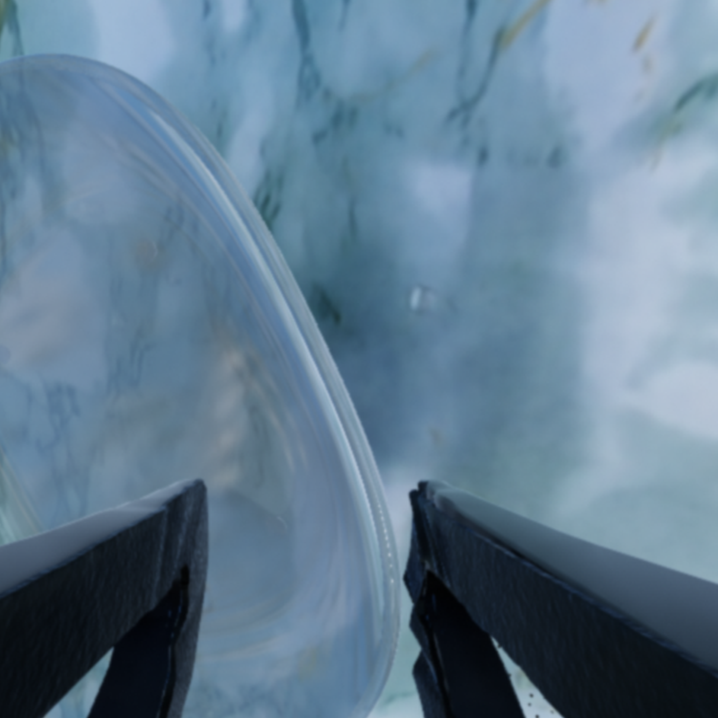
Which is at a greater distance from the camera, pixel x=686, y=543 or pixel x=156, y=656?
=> pixel x=686, y=543
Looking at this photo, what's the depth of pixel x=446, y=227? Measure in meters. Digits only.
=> 0.083
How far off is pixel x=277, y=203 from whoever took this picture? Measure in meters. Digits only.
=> 0.093
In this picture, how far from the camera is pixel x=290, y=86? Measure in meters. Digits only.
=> 0.087
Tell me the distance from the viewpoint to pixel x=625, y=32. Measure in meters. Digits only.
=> 0.069
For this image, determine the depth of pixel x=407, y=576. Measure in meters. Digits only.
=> 0.079
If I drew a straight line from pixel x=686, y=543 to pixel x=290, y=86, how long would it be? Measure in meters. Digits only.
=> 0.095
